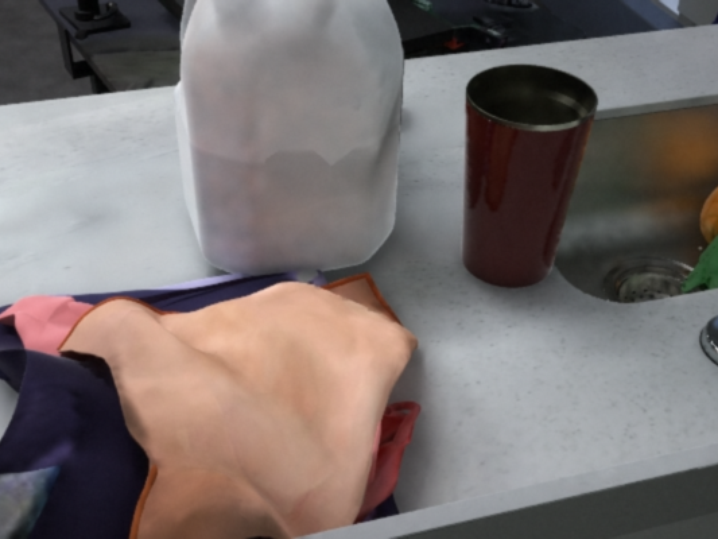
(1) How far does the white translucent plastic jug at (245, 119) lie from the point of view of this shot? Reply in plain English.
Solution: In this image, the depth of the white translucent plastic jug at (245, 119) is roughly 0.589 metres.
(2) How far does the spot at (310, 251) lie from the point of view of this shot? Reply in plain English.
Solution: In this image, the depth of the spot at (310, 251) is roughly 0.667 metres.
(3) How far does the dark red tumbler at (517, 208) lie from the point of view of this shot? Reply in plain English.
Solution: In this image, the depth of the dark red tumbler at (517, 208) is roughly 0.634 metres.
